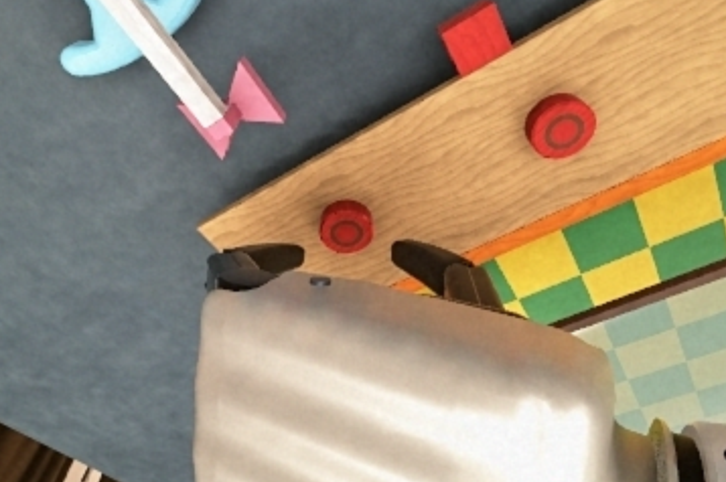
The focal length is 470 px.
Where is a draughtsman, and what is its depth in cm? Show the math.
Pixel: (341, 217)
Opposite edges: (345, 198), (345, 253)
Span in the image = 253 - 198 = 55 px
Physical span ≈ 2.7 cm
Distance from the camera = focal length · physical span / span in the image = 470 · 2.7 / 55 = 23.1 cm
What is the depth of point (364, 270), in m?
0.25
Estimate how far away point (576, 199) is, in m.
0.23
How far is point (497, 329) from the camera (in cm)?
10.4
